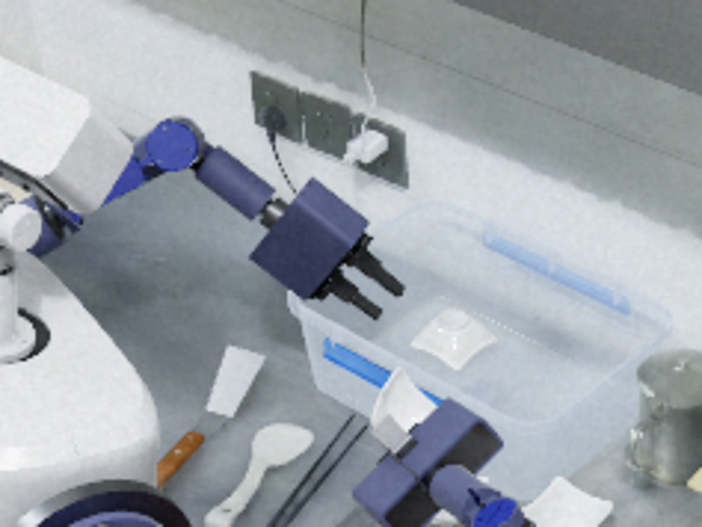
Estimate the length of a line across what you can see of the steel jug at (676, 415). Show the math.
Real size: about 16.7 cm
Opposite edges: (666, 483), (687, 349)
Size in pixels = sqrt((687 - 666)^2 + (483 - 349)^2) = 136 px
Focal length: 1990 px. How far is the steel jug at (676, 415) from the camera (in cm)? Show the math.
Distance from the camera = focal length * real size / size in pixels = 1990 * 16.7 / 136 = 244.4 cm
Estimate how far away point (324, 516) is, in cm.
231.7
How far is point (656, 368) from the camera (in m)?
2.308
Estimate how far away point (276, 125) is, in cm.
267.2
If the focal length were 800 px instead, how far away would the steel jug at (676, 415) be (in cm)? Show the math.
Distance from the camera = focal length * real size / size in pixels = 800 * 16.7 / 136 = 98.2 cm
